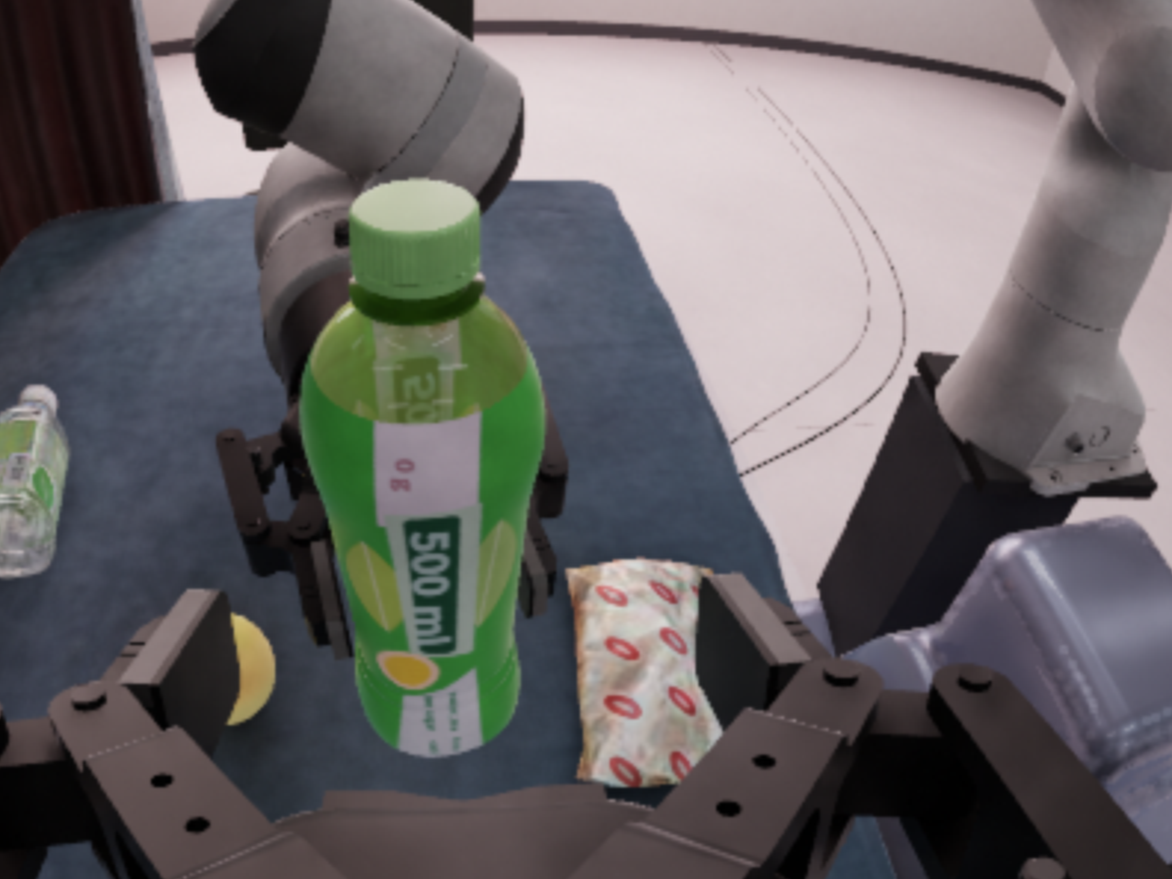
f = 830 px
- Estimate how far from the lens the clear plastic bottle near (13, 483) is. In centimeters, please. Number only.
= 47.5
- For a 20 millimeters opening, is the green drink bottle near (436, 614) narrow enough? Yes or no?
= no
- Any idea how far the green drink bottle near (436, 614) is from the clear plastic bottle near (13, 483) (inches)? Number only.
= 15.6
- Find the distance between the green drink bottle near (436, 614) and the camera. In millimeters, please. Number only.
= 236
